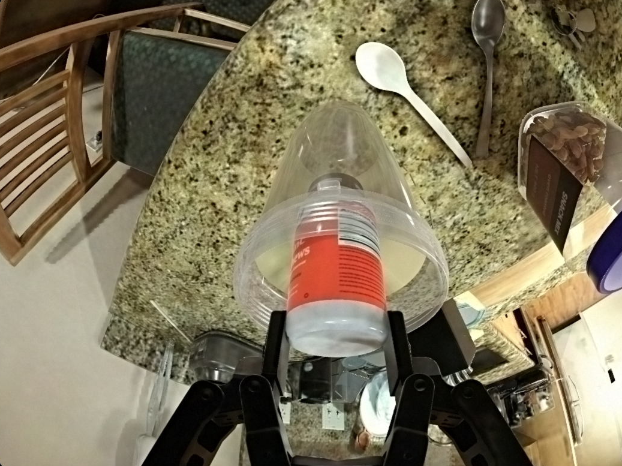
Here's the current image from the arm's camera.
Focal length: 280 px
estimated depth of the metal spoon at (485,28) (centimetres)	17
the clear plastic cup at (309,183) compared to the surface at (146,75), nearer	clear plastic cup at (309,183)
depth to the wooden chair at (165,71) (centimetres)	50
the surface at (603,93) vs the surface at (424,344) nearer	surface at (603,93)
